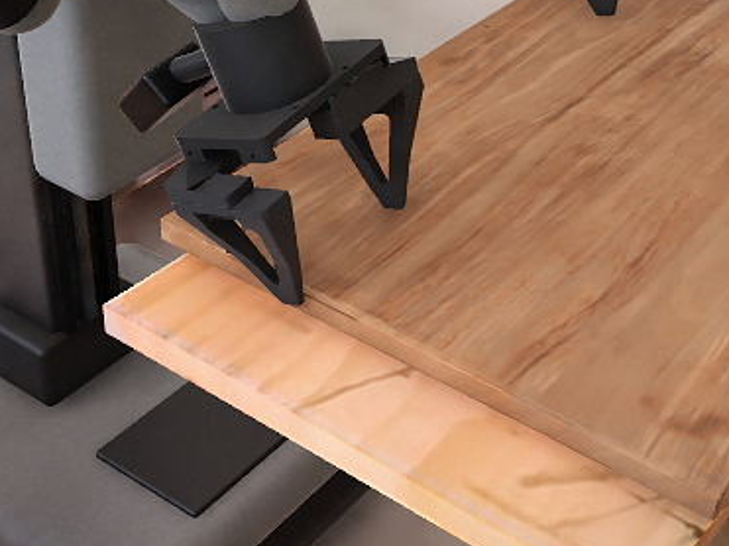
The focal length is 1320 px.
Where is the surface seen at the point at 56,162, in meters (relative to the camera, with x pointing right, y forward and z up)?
(-0.293, 1.257, 0.106)

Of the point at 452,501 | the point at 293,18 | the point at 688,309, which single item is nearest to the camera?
the point at 452,501

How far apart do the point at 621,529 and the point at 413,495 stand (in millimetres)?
93

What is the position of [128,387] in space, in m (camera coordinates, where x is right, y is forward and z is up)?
(-0.275, 1.546, -0.134)

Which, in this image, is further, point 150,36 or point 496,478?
point 150,36

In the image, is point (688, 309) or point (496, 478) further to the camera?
point (688, 309)

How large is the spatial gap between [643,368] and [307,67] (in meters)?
0.218

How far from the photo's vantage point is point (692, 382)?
0.632 m

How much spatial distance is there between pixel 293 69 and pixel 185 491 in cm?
85.8

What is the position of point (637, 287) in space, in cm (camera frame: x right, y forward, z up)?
(14.3, 69.0, -0.8)

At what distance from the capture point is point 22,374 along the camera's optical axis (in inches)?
59.44

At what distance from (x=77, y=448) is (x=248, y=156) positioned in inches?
36.02

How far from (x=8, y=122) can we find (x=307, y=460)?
1.608 ft

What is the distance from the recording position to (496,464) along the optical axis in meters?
0.603

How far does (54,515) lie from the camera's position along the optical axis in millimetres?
1385

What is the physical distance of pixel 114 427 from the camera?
58.77 inches

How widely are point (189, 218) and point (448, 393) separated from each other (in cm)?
15.5

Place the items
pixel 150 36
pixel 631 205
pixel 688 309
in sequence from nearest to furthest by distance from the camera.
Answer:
pixel 688 309
pixel 631 205
pixel 150 36

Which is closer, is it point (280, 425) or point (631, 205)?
point (280, 425)

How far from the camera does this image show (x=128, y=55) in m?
1.211

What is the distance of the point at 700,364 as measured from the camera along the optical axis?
0.642 m

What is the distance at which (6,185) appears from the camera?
1.395 metres

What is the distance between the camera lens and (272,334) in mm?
671
